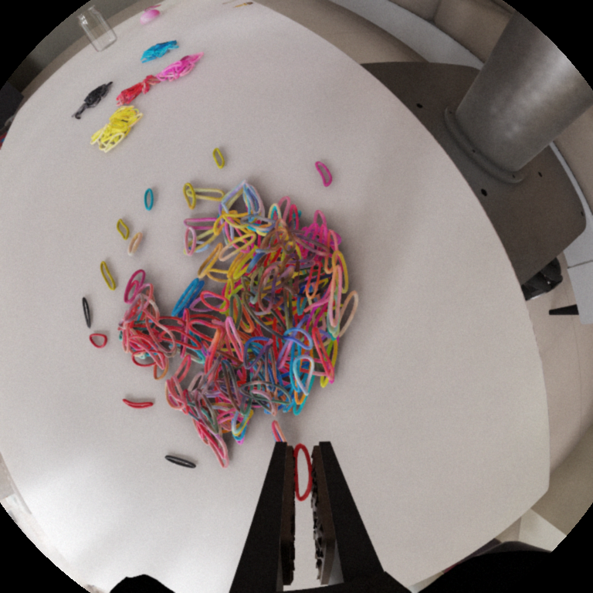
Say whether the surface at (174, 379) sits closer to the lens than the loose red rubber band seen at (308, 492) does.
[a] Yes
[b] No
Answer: b
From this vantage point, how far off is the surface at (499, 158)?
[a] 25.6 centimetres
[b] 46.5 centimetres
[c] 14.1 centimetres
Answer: a
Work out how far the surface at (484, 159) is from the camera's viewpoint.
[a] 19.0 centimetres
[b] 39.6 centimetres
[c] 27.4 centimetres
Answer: c
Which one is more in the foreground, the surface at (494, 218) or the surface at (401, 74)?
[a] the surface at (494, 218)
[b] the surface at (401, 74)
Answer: a
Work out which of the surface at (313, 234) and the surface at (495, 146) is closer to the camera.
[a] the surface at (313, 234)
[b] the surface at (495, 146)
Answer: a
